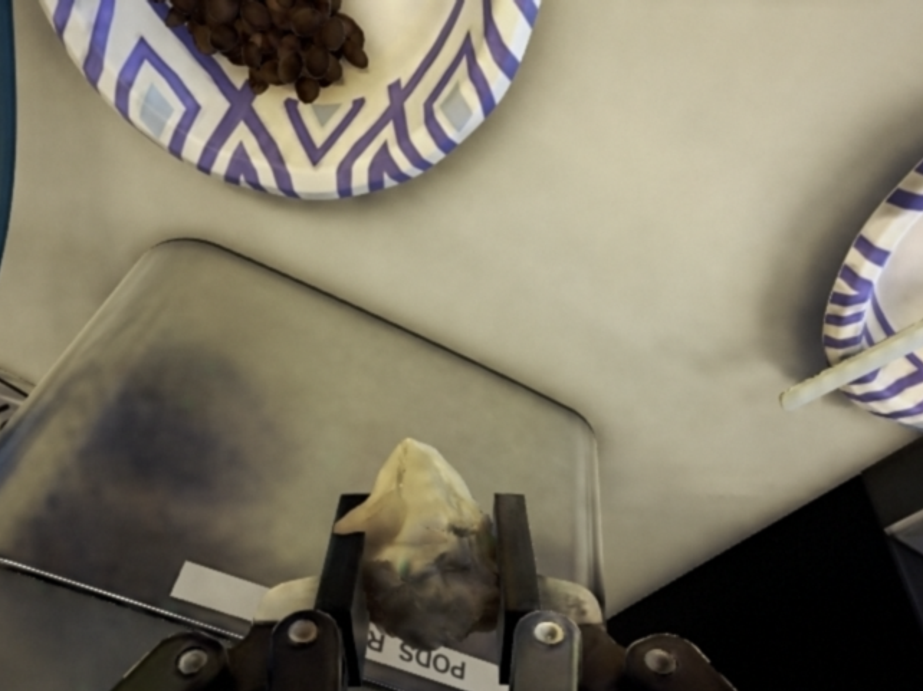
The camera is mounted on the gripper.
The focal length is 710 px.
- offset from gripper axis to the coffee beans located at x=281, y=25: 2.0 in to the left / 4.0 in up
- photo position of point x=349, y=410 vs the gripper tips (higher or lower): higher
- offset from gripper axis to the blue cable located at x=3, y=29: 5.3 in to the left / 4.0 in up
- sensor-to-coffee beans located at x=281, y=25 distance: 9.2 in
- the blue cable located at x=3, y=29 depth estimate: 8.6 in
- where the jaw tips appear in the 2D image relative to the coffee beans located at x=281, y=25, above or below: below
